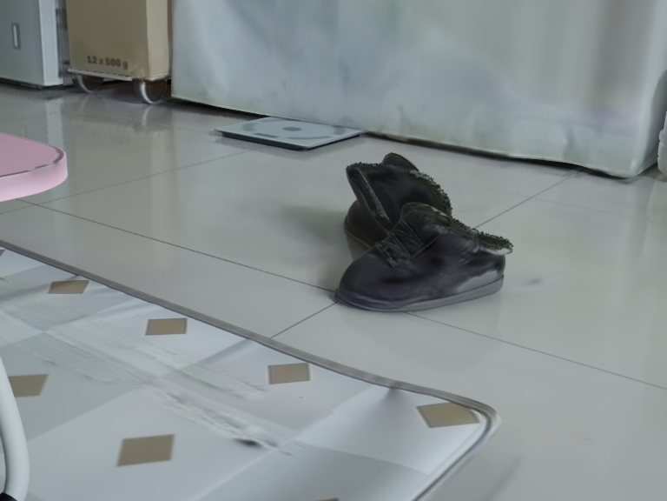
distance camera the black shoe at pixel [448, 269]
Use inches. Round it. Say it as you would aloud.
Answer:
forty-one inches
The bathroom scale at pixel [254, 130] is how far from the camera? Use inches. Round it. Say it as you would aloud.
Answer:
seventy-six inches
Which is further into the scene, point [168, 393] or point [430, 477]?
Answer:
point [168, 393]
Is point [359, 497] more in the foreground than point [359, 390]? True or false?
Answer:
true
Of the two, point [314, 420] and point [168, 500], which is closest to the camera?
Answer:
point [168, 500]
